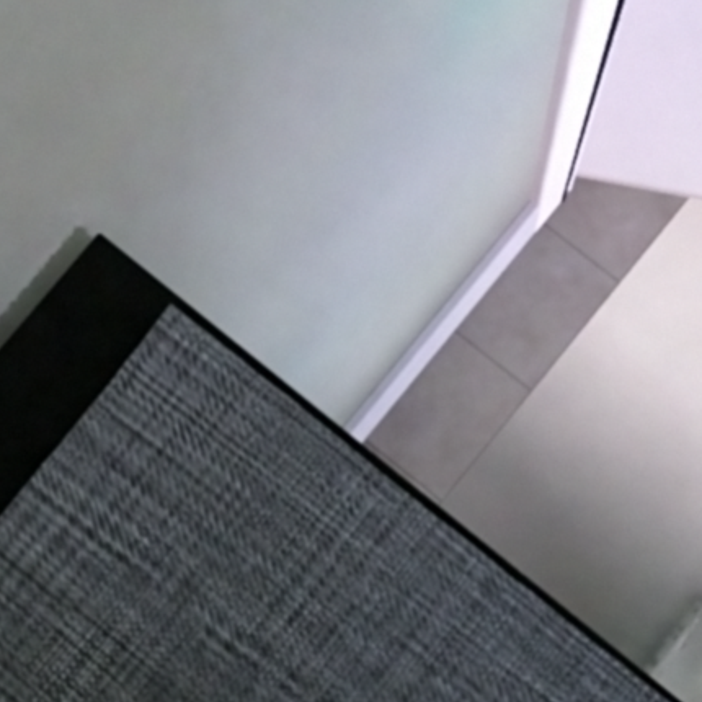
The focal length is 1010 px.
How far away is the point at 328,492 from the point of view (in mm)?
355

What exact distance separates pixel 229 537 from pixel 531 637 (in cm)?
11.1

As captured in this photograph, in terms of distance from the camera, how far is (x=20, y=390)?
0.377m

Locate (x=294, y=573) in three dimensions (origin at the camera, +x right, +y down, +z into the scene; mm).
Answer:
(-20, 78, 349)

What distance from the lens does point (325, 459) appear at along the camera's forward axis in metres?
0.358

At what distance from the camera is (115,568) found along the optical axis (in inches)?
14.02

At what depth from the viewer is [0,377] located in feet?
1.244

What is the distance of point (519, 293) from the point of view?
113.1 centimetres

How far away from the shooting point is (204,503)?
0.359m

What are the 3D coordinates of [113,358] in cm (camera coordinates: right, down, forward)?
(-8.5, 0.4, 37.7)

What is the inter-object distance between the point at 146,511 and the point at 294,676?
0.078 m

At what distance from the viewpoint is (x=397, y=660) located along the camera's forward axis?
1.111 feet

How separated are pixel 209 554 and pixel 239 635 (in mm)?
30

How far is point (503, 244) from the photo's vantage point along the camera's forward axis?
1.057 meters

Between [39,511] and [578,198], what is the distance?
35.25 inches

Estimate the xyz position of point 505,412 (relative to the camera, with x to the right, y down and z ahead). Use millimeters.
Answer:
(169, 69, 1101)
